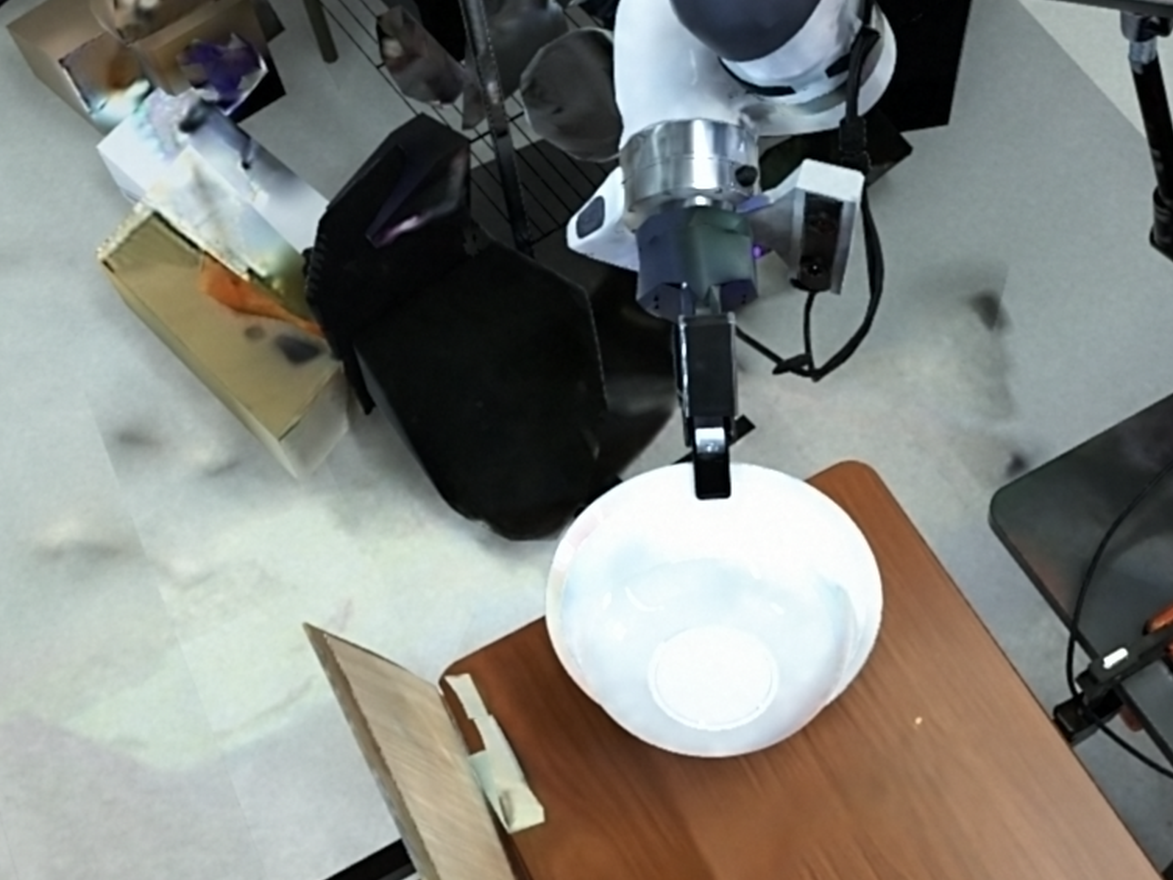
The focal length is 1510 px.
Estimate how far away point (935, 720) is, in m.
0.988
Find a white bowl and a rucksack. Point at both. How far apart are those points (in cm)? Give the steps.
White bowl: pixel (779, 567), depth ≈ 85.9 cm
Rucksack: pixel (464, 342), depth ≈ 181.7 cm
Difference across the image ≈ 36.5 cm
Depth difference = 181.7 − 85.9 = 95.8 cm
Total distance = √(difference across the image² + depth difference²) = √(36.5² + 95.8²) = 102.5 cm
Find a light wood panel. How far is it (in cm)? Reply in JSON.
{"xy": [407, 734], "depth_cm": 89.9}
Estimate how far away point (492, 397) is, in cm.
183.1
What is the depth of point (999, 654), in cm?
101.0
